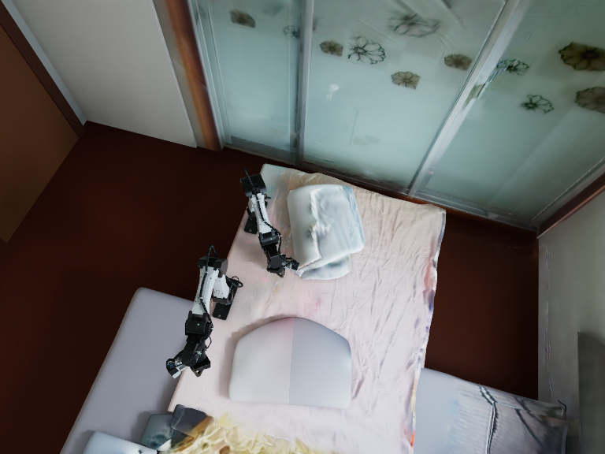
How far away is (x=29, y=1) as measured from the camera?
2072mm

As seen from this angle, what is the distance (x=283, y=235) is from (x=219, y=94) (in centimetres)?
100.4

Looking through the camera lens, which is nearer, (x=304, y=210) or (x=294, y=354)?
(x=294, y=354)

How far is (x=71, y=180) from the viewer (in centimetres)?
266.7

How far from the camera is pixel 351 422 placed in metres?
1.698

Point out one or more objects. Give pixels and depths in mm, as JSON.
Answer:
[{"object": "pillow", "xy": [324, 359], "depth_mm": 1764}, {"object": "pale folded quilt", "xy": [328, 216], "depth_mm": 1989}, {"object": "crumpled patterned blanket", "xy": [236, 433], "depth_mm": 1676}]

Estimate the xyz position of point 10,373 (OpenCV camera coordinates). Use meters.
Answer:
(-1.534, 0.768, 2.114)

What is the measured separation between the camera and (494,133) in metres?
2.085

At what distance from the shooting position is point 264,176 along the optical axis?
7.316 ft

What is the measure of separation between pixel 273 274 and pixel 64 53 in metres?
1.797

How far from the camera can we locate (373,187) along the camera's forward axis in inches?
107.65

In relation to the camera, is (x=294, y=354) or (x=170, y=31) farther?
(x=170, y=31)

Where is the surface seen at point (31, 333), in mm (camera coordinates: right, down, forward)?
(-1491, 587, 2210)

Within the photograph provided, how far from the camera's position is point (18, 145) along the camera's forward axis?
92.36 inches

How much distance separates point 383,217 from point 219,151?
1305mm

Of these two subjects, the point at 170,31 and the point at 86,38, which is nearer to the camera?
the point at 170,31

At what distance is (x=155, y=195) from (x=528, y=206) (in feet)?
7.799

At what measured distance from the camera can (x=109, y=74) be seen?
7.869ft
